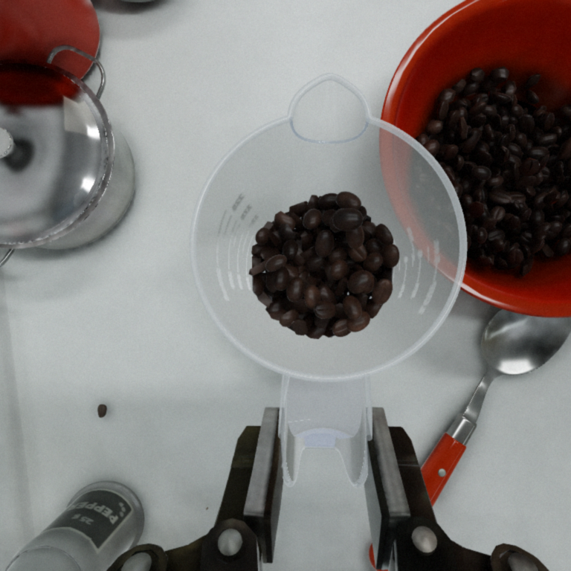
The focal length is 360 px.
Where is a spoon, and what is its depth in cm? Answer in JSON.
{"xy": [501, 353], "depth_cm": 21.8}
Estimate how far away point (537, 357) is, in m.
0.214
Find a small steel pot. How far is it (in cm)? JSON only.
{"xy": [114, 184], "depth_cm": 19.6}
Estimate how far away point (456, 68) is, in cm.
20.1
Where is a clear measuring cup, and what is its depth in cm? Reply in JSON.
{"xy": [326, 257], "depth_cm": 17.3}
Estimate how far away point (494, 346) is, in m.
0.218
